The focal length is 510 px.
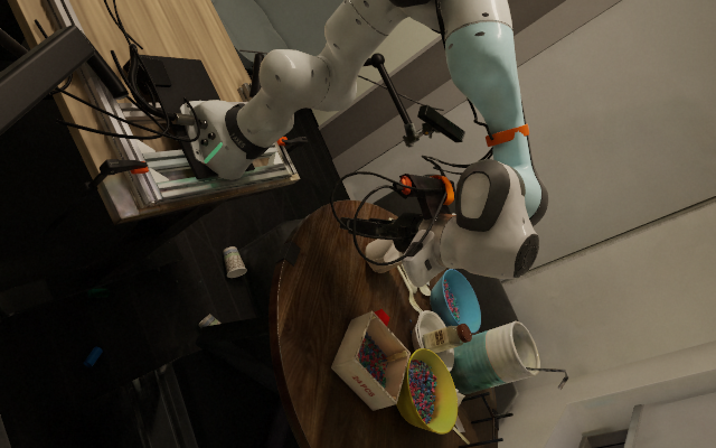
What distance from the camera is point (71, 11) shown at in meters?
1.142

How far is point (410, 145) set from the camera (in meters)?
1.506

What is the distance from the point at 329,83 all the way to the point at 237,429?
85.1 centimetres

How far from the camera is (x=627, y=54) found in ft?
7.456

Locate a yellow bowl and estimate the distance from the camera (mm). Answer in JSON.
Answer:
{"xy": [406, 407], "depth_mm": 1026}

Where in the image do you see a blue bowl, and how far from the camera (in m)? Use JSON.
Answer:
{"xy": [461, 286], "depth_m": 1.412}

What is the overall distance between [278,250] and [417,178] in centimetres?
137.5

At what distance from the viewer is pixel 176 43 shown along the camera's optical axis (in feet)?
4.622

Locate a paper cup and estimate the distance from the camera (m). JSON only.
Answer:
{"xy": [238, 270], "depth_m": 2.235}

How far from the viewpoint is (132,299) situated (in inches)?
72.14

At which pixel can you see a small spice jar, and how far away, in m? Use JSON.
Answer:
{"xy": [431, 341], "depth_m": 1.219}

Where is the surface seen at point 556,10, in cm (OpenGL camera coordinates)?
(93.5, 100.4, -240.1)

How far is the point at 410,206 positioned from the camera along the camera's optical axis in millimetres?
2490

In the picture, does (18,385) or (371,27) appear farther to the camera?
(18,385)

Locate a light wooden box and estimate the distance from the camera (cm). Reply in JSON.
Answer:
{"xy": [398, 361], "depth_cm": 107.4}

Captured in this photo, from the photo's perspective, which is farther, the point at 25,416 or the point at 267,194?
the point at 267,194

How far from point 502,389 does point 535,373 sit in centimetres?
134.7

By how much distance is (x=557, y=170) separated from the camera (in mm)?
2488

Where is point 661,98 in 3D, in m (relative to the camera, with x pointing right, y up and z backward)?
(1.322, 0.548, -2.219)

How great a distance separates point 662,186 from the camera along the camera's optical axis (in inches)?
88.69

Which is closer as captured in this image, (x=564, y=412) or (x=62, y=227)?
(x=62, y=227)

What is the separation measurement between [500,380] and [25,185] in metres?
1.625
